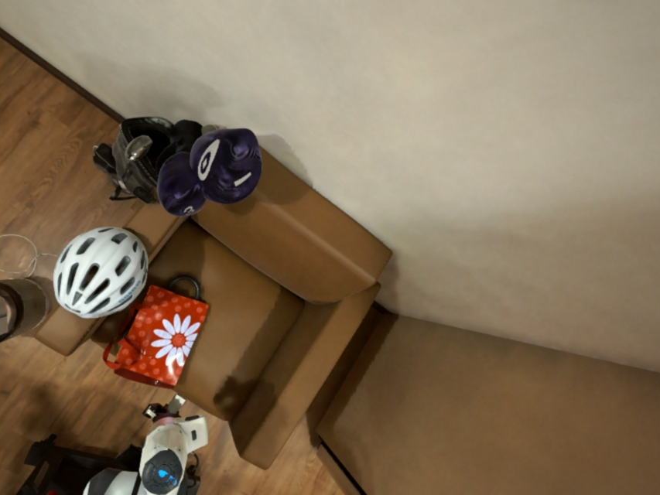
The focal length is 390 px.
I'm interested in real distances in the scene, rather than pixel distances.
What's the as-the-crow-flies distance from the spot at pixel (91,293) to the spot at pixel (114,252)?
=> 11 centimetres
Say the depth of the red bag seen at (170,332).
=> 125 centimetres
Determine whether the golf club seen at (179,183) is located at a distance greater than 55 centimetres from the camera. True or false?
=> True
How far does the camera sit from the spot at pixel (73,289)?
=> 92 centimetres
what is distance of the white helmet seen at (100,242) to the camera
=> 94 centimetres
Give the depth of the spot at pixel (114,252) relative to the camera.
=> 95 centimetres
How far do you reckon the red bag seen at (170,332) is from the white helmet seen at (100,242)?
=> 42 centimetres
